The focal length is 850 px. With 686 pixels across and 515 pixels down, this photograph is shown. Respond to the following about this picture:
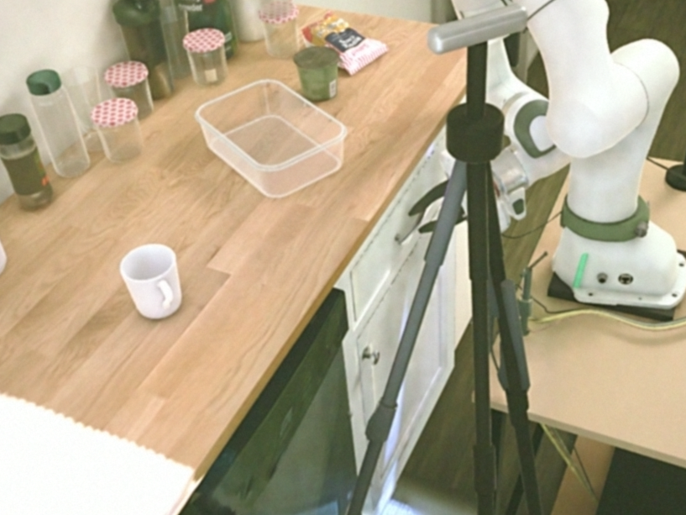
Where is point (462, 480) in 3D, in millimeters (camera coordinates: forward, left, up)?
(2099, -292, -548)

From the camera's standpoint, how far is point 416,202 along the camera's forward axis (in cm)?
168.0

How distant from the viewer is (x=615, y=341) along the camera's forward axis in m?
1.37

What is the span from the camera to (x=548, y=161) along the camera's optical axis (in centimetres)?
161.0

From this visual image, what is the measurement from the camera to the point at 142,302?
126.5 cm

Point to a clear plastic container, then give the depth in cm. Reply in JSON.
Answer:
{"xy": [285, 141], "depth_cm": 162.5}

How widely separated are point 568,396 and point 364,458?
1.065ft

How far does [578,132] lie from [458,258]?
91.3 centimetres

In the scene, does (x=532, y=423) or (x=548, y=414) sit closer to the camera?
(x=548, y=414)

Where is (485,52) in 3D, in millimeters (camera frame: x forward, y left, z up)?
(982, -164, 236)

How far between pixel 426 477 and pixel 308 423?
796mm

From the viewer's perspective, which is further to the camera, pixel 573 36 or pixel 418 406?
pixel 418 406

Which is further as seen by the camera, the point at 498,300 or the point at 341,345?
the point at 341,345

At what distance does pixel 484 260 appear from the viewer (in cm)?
110.2

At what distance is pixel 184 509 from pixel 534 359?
23.11 inches

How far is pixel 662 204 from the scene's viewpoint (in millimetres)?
1620

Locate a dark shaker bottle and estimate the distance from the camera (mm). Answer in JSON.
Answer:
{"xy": [154, 48], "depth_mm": 1702}

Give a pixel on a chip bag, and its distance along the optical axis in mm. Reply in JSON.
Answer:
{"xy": [354, 50], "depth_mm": 1813}

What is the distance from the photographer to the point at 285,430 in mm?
1272

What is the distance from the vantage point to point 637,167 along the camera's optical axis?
51.42 inches

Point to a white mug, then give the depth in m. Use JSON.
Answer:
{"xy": [138, 274], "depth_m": 1.305}

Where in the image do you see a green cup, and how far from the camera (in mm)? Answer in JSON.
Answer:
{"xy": [318, 90], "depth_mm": 1705}
